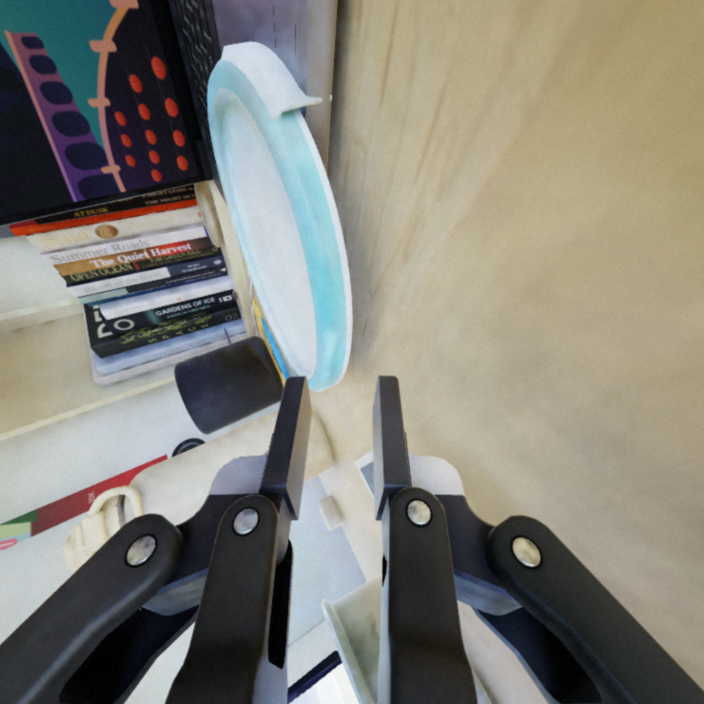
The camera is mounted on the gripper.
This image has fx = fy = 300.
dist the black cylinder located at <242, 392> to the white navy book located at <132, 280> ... 9 inches
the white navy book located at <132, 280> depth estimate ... 18 inches
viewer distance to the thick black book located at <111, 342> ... 20 inches
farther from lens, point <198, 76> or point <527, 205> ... Point <198, 76>
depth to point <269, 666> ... 2 inches
